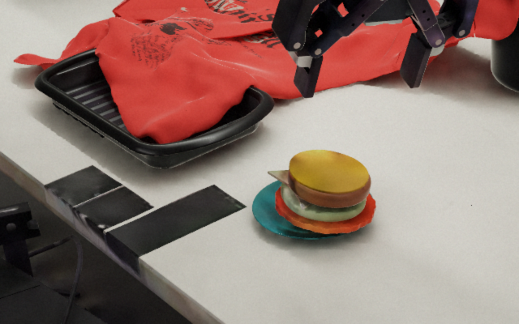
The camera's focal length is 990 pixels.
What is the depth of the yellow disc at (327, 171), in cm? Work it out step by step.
True size: about 6.4 cm
Endpoints: (288, 165), (368, 178)
Apparent size = sqrt((368 - 288)^2 + (178 - 165)^2) = 81 px
Distance = focal length * true size / apparent size = 990 * 6.4 / 81 = 78.2 cm
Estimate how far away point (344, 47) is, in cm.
106.9
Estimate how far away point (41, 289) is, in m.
0.79
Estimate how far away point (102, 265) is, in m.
2.12
